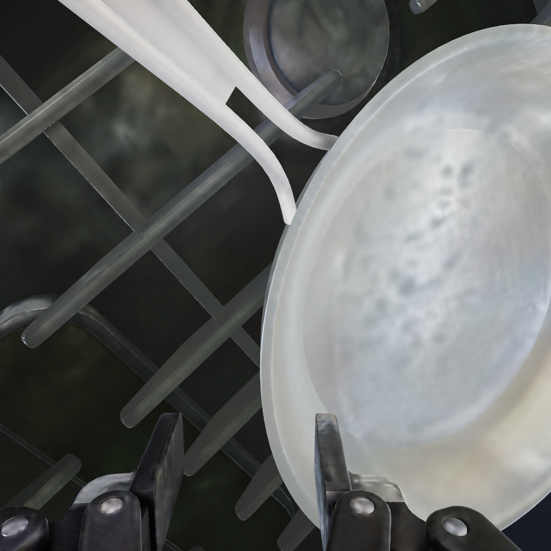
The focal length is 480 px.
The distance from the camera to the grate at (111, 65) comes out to 7 inches.
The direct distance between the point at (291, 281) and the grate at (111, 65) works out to 5 inches.
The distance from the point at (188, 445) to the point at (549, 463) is 9 inches.
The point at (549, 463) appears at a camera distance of 12 inches.
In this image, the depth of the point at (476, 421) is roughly 12 inches.
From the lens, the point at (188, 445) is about 10 inches away.
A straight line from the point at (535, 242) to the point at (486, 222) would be 2 inches long.
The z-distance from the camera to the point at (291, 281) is 9 inches.
